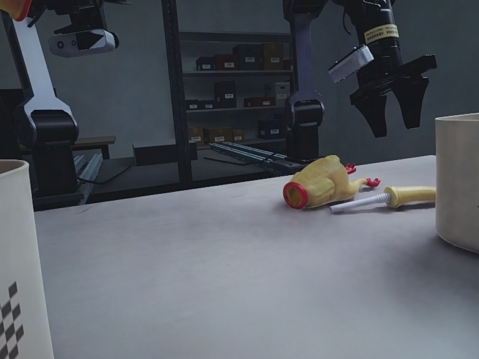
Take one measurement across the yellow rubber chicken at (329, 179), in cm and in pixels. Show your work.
Real span ~ 7.9 cm
Edge pixels: (324, 158), (334, 201)
Span in pixels = sqrt((334 - 324)**2 + (201 - 158)**2) = 44 px
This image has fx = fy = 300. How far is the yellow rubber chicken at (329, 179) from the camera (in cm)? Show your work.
Distance from the camera = focal length * real span / span in pixels = 300 * 7.9 / 44 = 53.9 cm
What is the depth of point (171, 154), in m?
1.154
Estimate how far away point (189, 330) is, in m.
0.244
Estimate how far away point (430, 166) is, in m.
0.794
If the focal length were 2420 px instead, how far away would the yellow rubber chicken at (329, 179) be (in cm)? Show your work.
Distance from the camera = focal length * real span / span in pixels = 2420 * 7.9 / 44 = 434.5 cm
